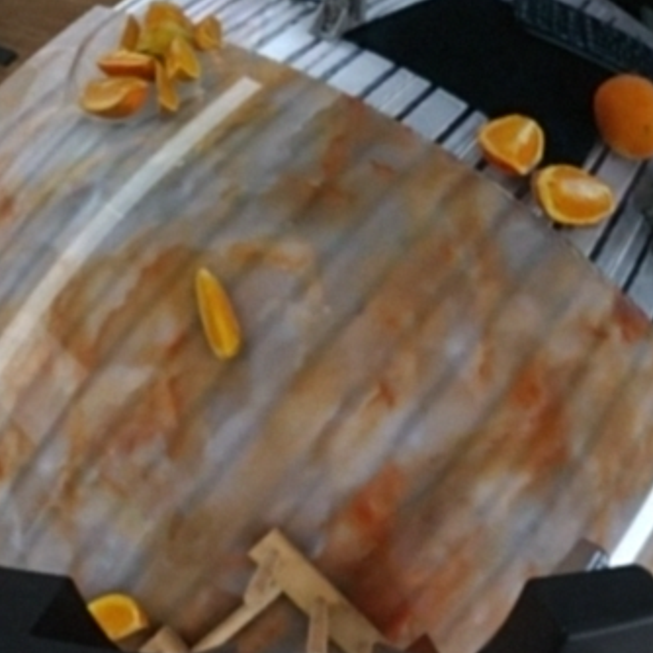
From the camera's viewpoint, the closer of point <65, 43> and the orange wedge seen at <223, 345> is the orange wedge seen at <223, 345>.
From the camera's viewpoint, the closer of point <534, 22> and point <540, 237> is point <540, 237>.
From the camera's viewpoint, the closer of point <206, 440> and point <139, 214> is point <206, 440>.
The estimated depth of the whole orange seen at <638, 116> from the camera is 32.1 cm.
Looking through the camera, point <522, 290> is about 33.4 cm away.
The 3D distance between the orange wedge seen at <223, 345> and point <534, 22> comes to 47.5 cm.
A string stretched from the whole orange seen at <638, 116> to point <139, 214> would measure 43.4 cm.
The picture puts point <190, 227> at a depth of 34.3 cm.
